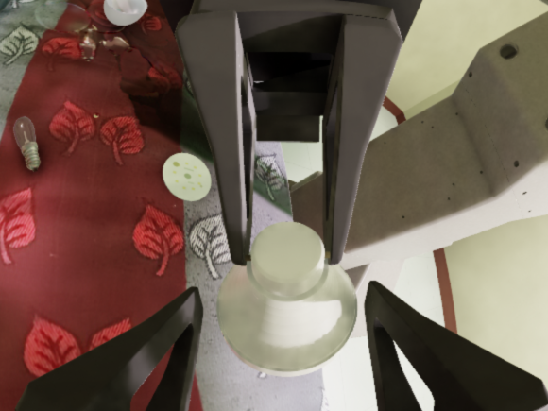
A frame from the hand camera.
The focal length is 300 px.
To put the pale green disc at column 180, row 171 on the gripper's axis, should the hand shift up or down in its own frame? down
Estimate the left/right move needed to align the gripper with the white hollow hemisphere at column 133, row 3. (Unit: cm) left 20.6cm
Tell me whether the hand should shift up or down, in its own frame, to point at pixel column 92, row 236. down
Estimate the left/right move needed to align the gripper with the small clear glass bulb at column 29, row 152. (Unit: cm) left 21.3cm
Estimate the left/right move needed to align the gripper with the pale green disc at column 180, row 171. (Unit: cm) left 10.8cm
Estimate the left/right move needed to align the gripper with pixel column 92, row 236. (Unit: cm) left 16.2cm
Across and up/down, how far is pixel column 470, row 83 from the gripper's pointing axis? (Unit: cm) right 25.9cm / up 8.8cm
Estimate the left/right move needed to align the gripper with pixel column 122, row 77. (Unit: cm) left 18.6cm
